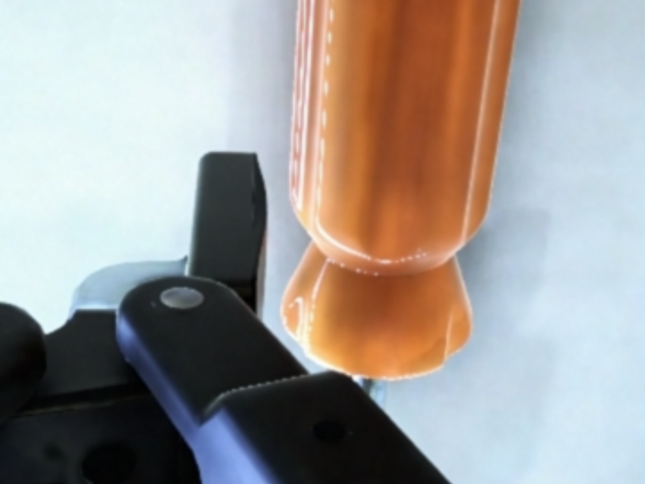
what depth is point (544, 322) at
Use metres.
0.224 metres
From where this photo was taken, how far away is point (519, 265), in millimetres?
219 millimetres
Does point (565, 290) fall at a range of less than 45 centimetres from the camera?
Yes
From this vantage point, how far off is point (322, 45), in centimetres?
17.6 centimetres
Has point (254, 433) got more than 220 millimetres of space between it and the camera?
No
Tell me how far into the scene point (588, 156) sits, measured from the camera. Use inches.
8.2 inches
